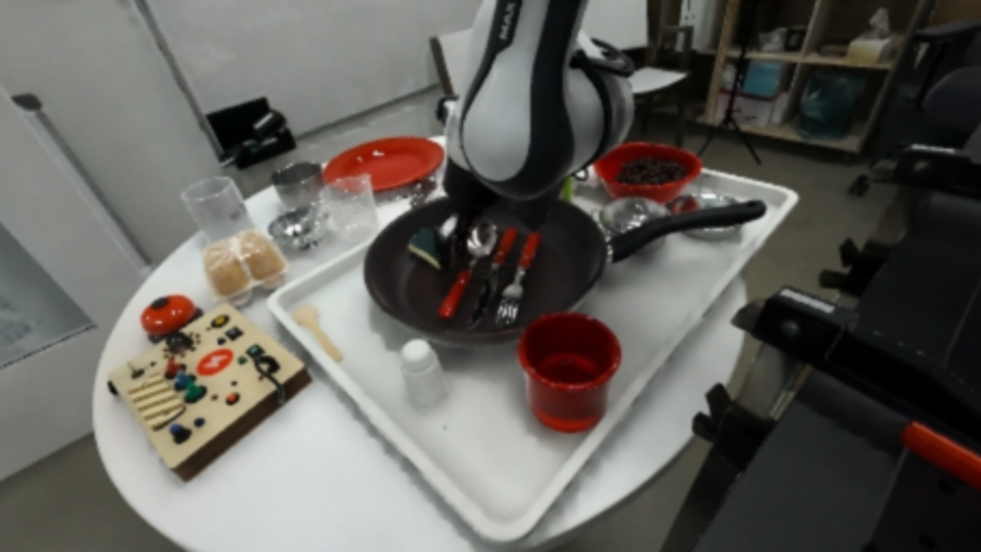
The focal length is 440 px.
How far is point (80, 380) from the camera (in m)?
1.298
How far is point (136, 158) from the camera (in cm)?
135.5
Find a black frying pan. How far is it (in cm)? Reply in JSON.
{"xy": [563, 283], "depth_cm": 57.5}
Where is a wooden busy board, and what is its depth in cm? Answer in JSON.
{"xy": [220, 382], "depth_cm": 48.4}
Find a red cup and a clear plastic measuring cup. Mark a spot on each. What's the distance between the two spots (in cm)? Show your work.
Red cup: at (563, 378), depth: about 46.2 cm
Clear plastic measuring cup: at (339, 195), depth: about 73.6 cm
Difference in the image plane: about 40.3 cm
Depth difference = 73.6 - 46.2 = 27.4 cm
Total distance = sqrt(difference in the image plane^2 + depth difference^2) = sqrt(40.3^2 + 27.4^2) = 48.7 cm
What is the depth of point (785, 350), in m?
0.198
